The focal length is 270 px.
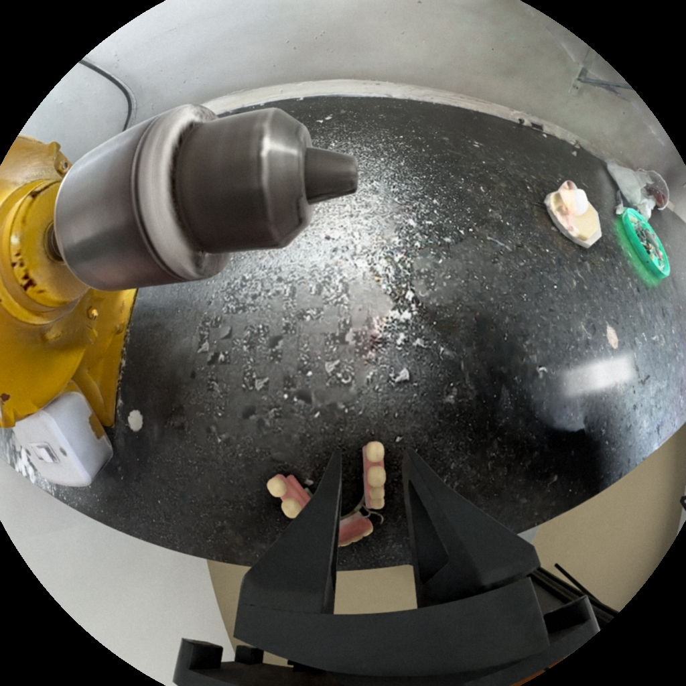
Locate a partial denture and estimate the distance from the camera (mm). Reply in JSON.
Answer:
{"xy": [372, 471], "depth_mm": 116}

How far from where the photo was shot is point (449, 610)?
1.29 inches

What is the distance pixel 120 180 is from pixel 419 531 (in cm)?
13.9

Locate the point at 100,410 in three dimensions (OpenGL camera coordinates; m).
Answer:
(-0.167, -0.046, -0.125)

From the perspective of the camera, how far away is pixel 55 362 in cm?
7.4

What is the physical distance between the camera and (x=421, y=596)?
0.068 m

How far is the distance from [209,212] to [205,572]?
1374mm

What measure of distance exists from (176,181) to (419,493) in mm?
116

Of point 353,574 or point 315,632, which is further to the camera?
point 353,574

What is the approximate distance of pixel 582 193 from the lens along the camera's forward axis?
0.154 m

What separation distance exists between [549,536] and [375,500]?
1485 millimetres

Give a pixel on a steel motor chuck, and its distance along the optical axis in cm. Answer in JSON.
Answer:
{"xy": [240, 179], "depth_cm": 3.2}

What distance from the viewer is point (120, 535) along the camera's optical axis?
0.418 meters

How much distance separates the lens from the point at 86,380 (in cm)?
12.1

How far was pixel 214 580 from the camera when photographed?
0.758 m

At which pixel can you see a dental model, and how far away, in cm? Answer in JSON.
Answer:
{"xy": [585, 218], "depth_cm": 16.4}

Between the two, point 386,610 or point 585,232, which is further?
point 386,610

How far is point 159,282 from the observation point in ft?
0.147

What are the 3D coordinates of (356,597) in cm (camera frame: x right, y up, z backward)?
(5.5, -106.6, -75.2)

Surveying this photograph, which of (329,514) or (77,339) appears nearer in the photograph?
(329,514)
